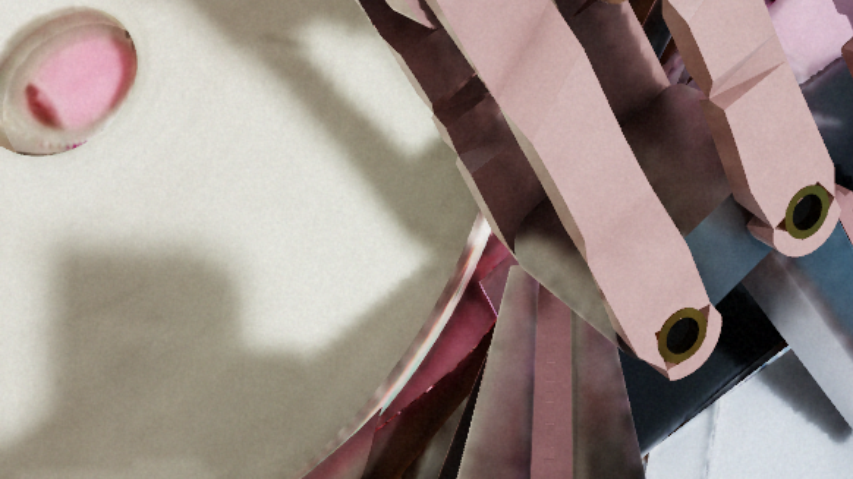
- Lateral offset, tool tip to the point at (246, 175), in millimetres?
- Left 55 mm
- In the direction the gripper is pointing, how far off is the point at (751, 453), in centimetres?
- ~0.9 cm
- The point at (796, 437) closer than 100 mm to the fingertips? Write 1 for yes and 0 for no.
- 1
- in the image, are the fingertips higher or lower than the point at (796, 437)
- Higher
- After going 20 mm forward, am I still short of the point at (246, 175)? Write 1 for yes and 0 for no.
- 1
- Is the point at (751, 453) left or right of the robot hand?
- Right
